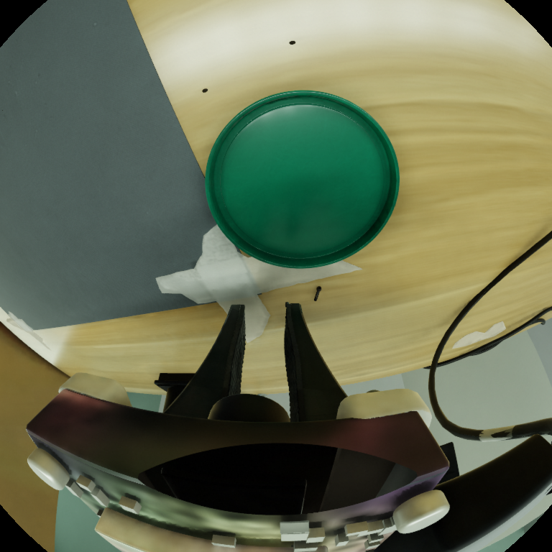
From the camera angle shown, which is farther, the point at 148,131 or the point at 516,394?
the point at 516,394

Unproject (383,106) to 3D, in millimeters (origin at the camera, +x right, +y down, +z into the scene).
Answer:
(45, -71, 79)

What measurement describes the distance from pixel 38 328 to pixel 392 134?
0.427 m

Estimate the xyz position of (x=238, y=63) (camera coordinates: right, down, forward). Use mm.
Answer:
(-14, -81, 69)

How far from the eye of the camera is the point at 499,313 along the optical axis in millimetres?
184

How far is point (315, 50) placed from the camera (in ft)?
0.214

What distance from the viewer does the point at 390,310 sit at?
0.569 ft

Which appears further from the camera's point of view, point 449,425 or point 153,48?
point 449,425

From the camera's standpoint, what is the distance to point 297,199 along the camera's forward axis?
10.7 cm

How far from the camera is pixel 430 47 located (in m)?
0.055

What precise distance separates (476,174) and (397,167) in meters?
0.055

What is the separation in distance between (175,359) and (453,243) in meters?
0.269

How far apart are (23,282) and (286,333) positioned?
27.0 centimetres

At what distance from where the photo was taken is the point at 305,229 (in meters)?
0.120

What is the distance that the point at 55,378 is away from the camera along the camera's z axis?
32.6cm

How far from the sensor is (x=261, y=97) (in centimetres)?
8.0

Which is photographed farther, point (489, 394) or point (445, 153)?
point (489, 394)
